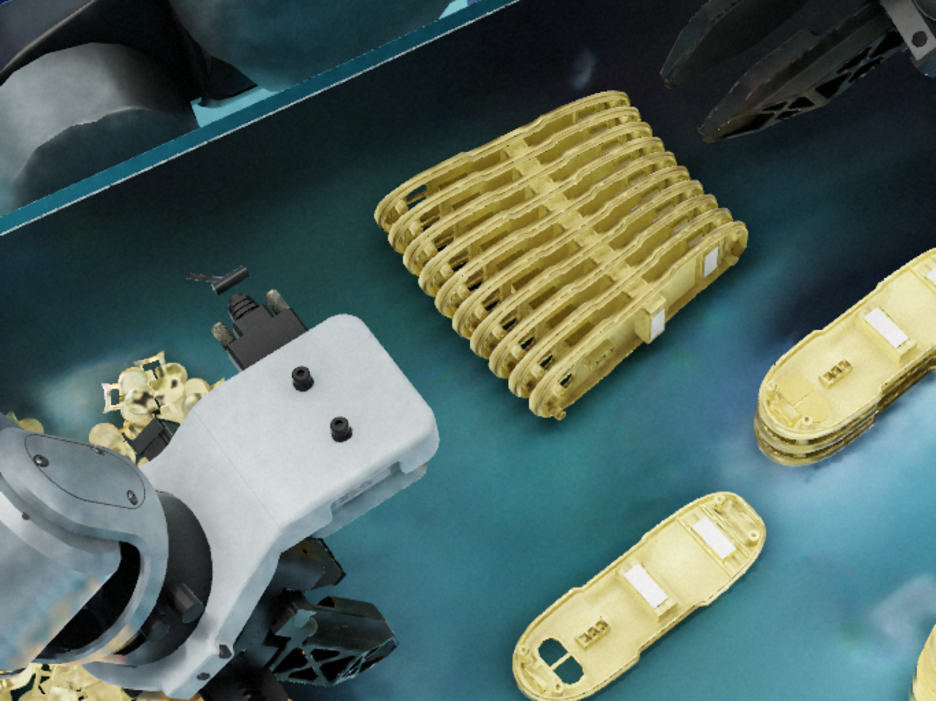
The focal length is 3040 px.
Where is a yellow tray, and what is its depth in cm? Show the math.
Location: (625, 329)
Opposite edges: (533, 411), (745, 228)
Apparent size = sqrt((745 - 533)^2 + (411 - 228)^2) = 280 px
Real size ≈ 9.8 cm
Distance from the camera = focal length * real size / apparent size = 3040 * 9.8 / 280 = 106.4 cm
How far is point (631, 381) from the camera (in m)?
1.042
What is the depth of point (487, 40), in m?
1.108
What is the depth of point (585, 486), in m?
1.024
